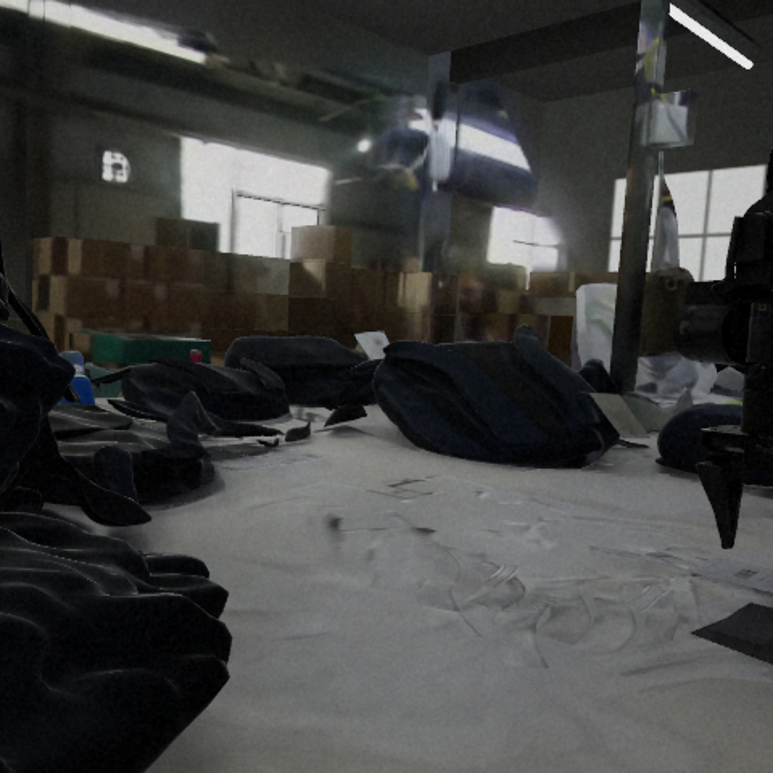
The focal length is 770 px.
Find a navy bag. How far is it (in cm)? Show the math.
Position in the image: (413, 388)
Edges: (359, 378), (597, 404)
Size in pixels = √((597 - 359)² + (404 - 378)²) = 239 px
Real size ≈ 45.7 cm
Depth = focal length · real size / size in pixels = 770 · 45.7 / 239 = 147.2 cm
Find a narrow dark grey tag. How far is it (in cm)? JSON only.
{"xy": [768, 625], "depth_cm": 60.5}
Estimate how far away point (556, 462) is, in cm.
123.6
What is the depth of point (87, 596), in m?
0.294
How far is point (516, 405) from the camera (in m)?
1.340
